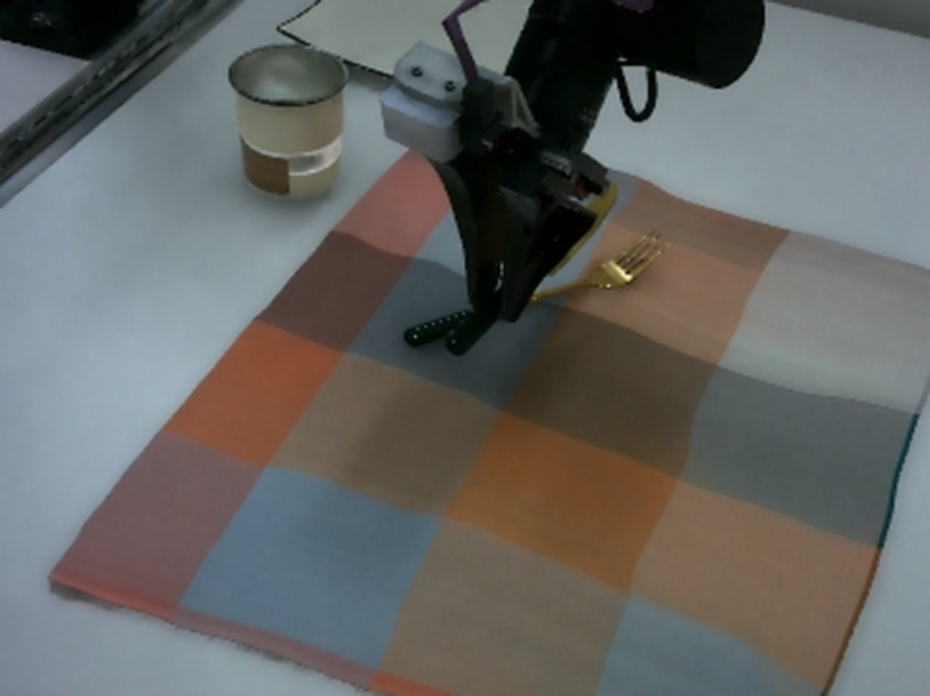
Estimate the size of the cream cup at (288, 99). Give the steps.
Actual size ≈ 10.6 cm
Edge pixels: (288, 43), (288, 197)
Apparent size = 197 - 43 = 154 px
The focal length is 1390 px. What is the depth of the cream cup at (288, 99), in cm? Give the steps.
Depth = focal length × actual size / apparent size = 1390 × 10.6 / 154 = 95.7 cm
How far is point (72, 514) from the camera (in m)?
0.74
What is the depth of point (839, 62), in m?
1.16
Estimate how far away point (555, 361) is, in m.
0.85
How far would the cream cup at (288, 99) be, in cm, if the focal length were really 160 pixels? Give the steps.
Depth = focal length × actual size / apparent size = 160 × 10.6 / 154 = 11.0 cm
